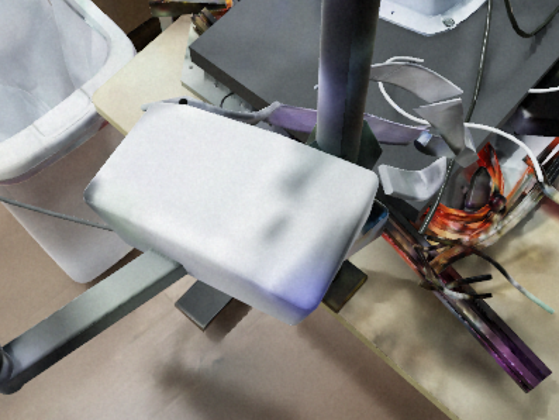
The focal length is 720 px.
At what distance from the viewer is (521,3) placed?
0.794m

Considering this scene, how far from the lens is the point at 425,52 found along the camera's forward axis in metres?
0.767

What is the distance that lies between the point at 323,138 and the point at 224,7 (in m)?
0.432

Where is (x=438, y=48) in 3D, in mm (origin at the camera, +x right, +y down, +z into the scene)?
(165, -169, 769)

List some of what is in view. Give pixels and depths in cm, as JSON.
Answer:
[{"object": "white rounded box", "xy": [279, 202], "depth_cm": 40.9}]

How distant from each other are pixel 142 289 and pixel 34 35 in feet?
2.980

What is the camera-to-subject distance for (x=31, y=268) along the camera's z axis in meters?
1.499

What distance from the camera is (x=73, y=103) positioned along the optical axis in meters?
0.996

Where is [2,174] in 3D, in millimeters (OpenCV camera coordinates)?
(-386, -49, 963)

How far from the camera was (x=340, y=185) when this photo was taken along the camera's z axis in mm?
410

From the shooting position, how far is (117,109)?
0.815 metres

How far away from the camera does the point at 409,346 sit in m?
0.697

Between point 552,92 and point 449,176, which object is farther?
point 552,92

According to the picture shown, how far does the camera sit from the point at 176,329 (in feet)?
4.745

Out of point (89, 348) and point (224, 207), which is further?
point (89, 348)

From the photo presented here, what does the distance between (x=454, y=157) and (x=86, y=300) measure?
0.322 m

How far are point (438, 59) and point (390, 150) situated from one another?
0.122m

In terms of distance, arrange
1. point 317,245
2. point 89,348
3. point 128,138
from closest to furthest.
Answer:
point 317,245
point 128,138
point 89,348
